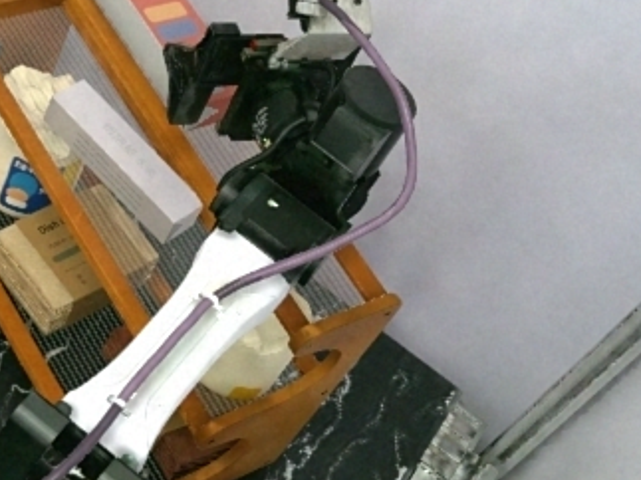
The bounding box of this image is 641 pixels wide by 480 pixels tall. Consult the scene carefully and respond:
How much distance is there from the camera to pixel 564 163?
1325 millimetres

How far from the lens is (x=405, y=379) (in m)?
1.503

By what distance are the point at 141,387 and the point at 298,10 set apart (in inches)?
11.70

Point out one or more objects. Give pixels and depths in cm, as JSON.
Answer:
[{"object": "pale grey box", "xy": [118, 169], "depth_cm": 126.9}]

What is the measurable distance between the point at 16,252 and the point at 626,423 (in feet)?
1.890

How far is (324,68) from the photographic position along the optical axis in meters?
1.014

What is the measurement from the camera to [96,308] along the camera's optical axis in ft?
4.485

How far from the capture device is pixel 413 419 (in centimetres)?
147.7

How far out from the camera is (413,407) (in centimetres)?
148.6

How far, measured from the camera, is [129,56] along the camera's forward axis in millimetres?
1203

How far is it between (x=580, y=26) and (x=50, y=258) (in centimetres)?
52.7

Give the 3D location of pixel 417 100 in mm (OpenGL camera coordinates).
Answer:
(92, 133, -1357)

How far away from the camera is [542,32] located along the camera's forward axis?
125.0 centimetres

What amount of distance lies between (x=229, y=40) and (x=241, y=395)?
1.075 ft

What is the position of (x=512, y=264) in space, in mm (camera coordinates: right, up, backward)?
(191, -25, -1428)
